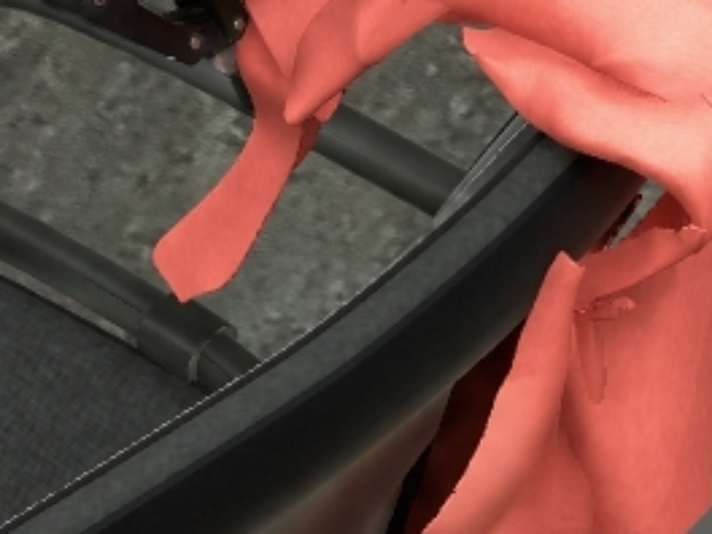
<question>From the camera's point of view, is the surface at (362,187) more than 1.6 m away?</question>
<answer>Yes.</answer>
<question>depth of the surface at (365,233)
Measure in m.</question>
<answer>Depth: 2.40 m.</answer>
<question>Do you think the surface at (163,454) or the surface at (419,155) is closer to the camera?</question>
<answer>It looks like the surface at (163,454) is nearer.</answer>
<question>Estimate the distance between the camera and the surface at (351,182). Measure in m.</question>
<answer>2.43 m.</answer>
<question>How far from the camera would you say the surface at (227,527) is in m?</question>
<answer>Roughly 0.97 m from the viewpoint.</answer>
